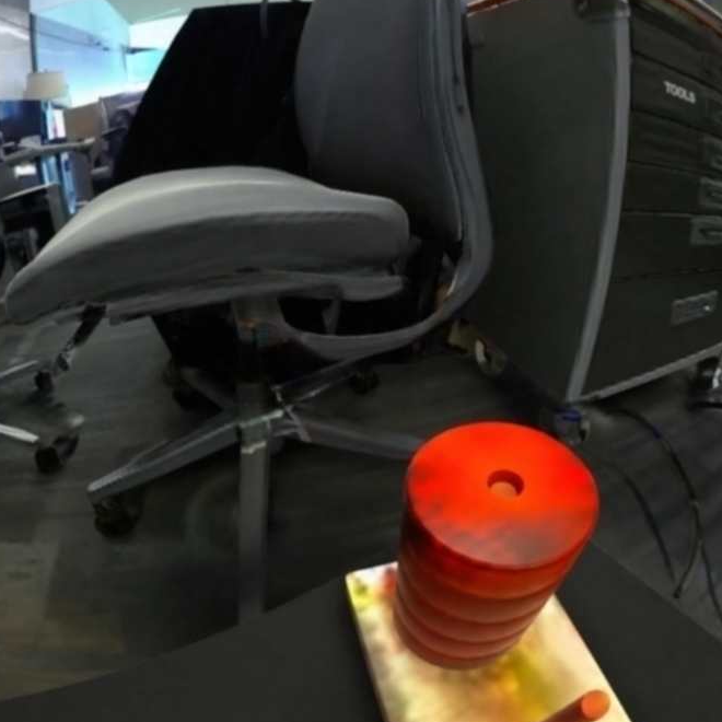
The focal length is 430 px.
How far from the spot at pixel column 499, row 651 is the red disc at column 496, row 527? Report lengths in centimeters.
4.3 centimetres.
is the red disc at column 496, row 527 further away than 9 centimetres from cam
Nope.
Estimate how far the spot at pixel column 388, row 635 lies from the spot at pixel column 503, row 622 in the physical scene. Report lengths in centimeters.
3.8 centimetres.
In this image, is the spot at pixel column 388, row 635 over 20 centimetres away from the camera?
Nope.
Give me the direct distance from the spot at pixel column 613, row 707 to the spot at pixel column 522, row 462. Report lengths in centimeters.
7.3 centimetres.
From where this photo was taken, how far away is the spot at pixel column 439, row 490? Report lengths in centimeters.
7.1 centimetres.
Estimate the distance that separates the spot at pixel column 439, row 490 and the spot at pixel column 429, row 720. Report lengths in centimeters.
5.9 centimetres.
